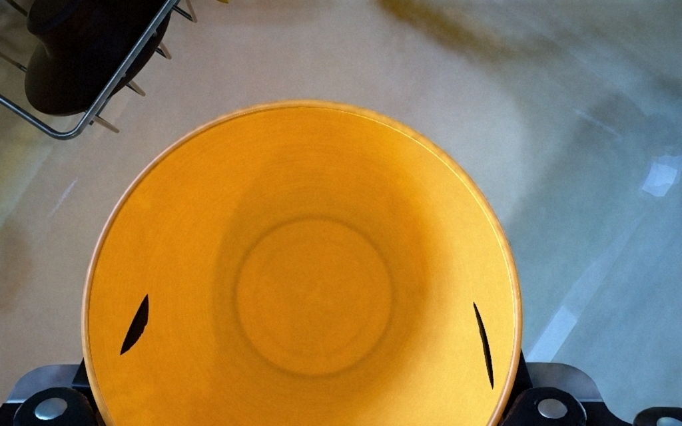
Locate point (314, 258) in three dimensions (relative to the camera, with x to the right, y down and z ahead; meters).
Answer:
(-0.007, 0.013, 0.214)

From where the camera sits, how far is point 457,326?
16.9 centimetres

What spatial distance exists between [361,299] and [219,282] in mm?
39

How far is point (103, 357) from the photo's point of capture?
0.14 meters

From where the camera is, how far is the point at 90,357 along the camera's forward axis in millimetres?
131

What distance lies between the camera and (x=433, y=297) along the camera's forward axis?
190 mm

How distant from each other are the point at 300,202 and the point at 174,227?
0.05 meters

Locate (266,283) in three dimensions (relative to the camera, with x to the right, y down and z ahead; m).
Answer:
(-0.021, 0.019, 0.213)

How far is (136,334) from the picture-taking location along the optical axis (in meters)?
0.15

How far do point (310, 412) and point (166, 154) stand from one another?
0.299 ft

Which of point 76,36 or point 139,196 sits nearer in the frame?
point 139,196

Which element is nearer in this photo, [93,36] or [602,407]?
[602,407]

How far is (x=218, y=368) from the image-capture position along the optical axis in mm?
194

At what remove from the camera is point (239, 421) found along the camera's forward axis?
0.582 feet

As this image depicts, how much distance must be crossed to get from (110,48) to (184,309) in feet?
0.63

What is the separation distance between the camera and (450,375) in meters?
0.16

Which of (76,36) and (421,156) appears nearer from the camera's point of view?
(421,156)
